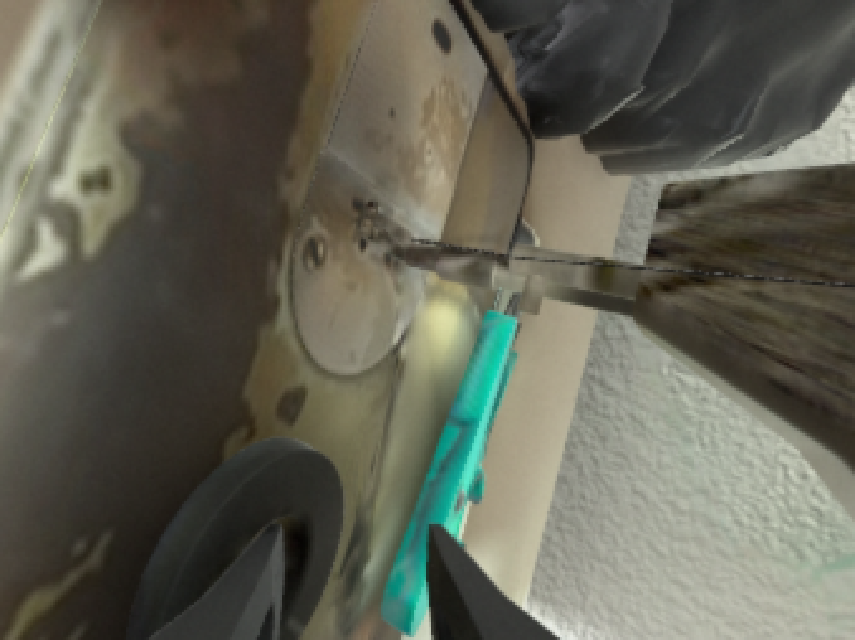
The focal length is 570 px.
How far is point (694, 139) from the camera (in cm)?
26.0
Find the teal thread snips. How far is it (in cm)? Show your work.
Position in the image: (462, 457)
Edge pixels: (400, 632), (515, 320)
Apparent size = √((515 − 400)² + (632 − 320)²) = 333 px
Actual size ≈ 10.7 cm
Depth = focal length × actual size / apparent size = 570 × 10.7 / 333 = 18.3 cm
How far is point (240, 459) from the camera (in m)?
0.112
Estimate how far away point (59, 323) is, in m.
0.080
